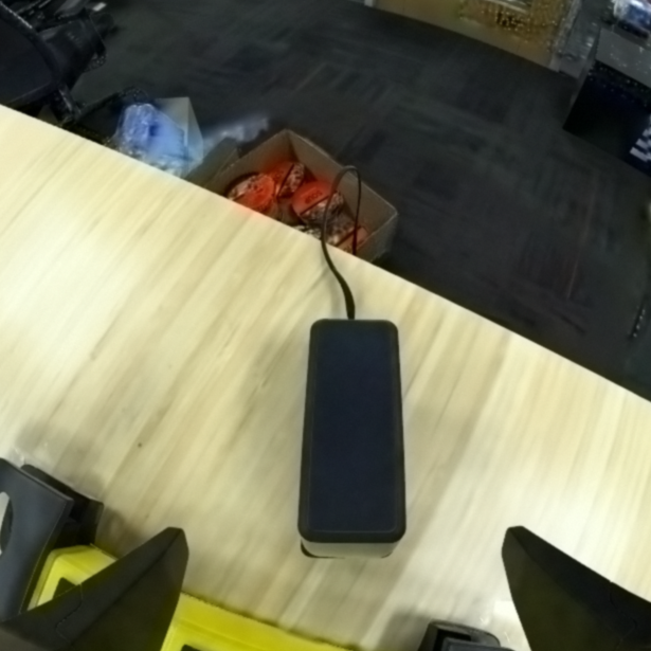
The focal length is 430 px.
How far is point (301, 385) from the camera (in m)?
0.200
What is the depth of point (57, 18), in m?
0.853
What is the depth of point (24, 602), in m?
0.109
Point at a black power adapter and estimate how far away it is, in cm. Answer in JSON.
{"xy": [369, 458], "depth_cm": 11.6}
